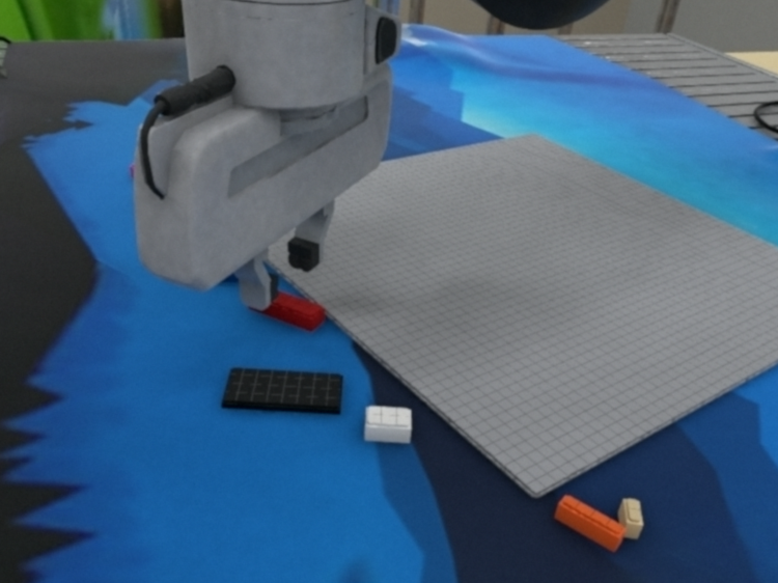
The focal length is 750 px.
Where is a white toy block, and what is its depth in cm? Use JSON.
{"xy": [389, 421], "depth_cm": 38.9}
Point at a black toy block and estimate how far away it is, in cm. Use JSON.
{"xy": [255, 386], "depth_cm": 41.1}
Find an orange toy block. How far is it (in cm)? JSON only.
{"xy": [568, 511], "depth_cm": 35.4}
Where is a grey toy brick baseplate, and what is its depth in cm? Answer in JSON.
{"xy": [551, 368], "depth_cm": 45.4}
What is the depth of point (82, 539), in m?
0.325
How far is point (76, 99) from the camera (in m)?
0.756
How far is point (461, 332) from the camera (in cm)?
47.6
